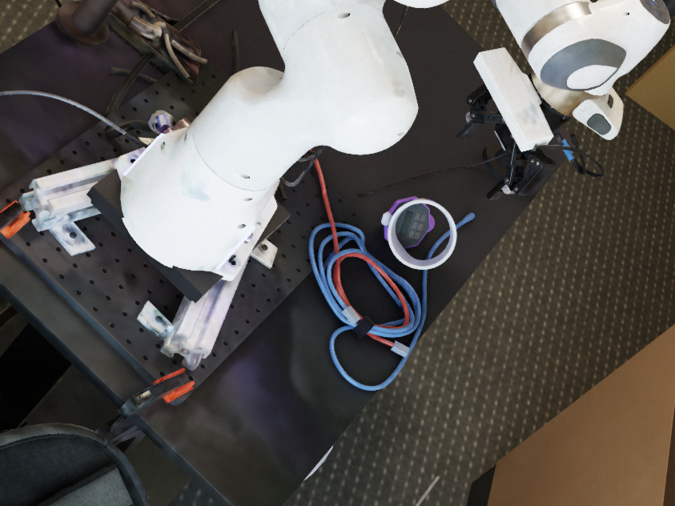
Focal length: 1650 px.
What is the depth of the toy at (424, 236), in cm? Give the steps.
Actual size ~ 10.5 cm
Opposite edges: (392, 205), (447, 259)
Size in pixels = sqrt((447 - 392)**2 + (259 - 205)**2) = 77 px
Distance = focal length * actual size / size in pixels = 1650 * 10.5 / 77 = 225.0 cm
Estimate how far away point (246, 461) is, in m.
1.831
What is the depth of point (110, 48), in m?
2.062
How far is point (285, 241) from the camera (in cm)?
204.0
